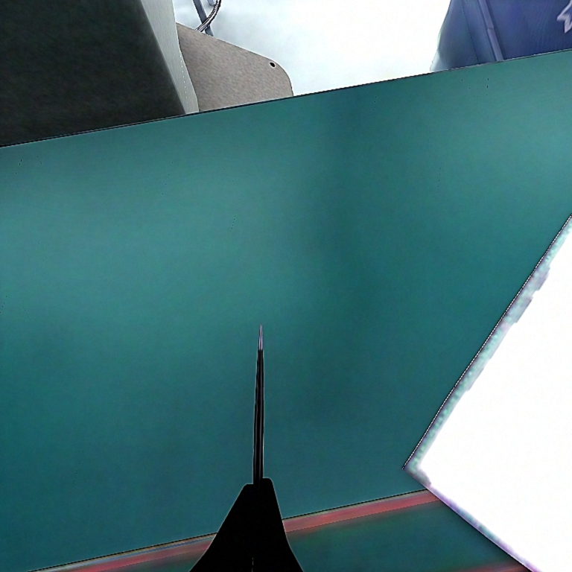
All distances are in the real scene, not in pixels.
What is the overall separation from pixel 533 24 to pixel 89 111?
46.1 cm

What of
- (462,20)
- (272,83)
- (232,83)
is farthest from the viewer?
(272,83)

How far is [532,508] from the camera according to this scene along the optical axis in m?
0.167

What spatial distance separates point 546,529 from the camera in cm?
16.4

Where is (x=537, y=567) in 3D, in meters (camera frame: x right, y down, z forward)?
(0.116, 0.130, 0.161)

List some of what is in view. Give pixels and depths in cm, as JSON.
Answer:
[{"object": "black tweezers", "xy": [260, 417], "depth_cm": 12.0}]

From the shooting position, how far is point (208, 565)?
0.260 feet

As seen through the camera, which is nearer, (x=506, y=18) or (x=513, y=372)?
(x=513, y=372)

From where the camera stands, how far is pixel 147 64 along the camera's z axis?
0.221 meters

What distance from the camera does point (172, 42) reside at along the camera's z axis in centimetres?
27.3

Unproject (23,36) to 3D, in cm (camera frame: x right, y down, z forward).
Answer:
(-14.5, -13.7, 19.1)

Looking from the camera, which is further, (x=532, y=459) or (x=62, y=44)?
(x=62, y=44)

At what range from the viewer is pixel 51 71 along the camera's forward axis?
213 millimetres

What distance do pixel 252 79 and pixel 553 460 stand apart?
687mm

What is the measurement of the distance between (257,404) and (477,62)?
1.775 ft

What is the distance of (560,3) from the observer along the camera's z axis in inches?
13.84

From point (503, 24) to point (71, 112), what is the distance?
482 millimetres

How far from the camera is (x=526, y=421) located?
0.580 feet
